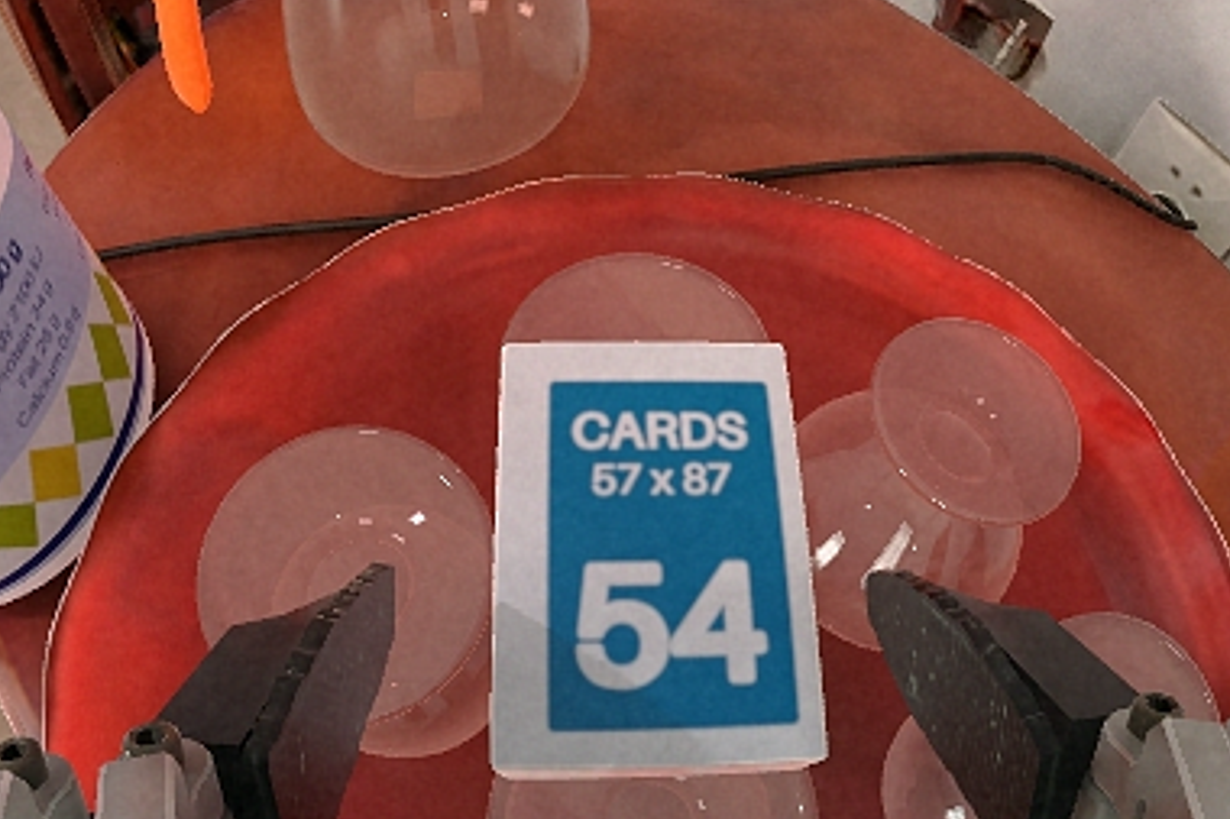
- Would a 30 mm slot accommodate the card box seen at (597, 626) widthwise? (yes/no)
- no
